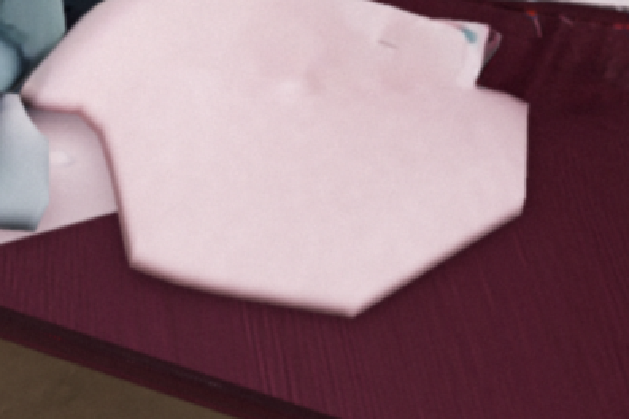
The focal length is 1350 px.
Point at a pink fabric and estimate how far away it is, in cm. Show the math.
Pixel: (294, 148)
Edge pixels: (30, 76), (524, 199)
Apparent span = √((524 - 30)² + (199 - 76)²) = 509 px
Physical span ≈ 26.1 cm
Depth = focal length · physical span / apparent span = 1350 · 26.1 / 509 = 69.2 cm
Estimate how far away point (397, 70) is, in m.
0.71
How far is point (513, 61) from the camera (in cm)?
74.1
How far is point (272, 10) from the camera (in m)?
0.74
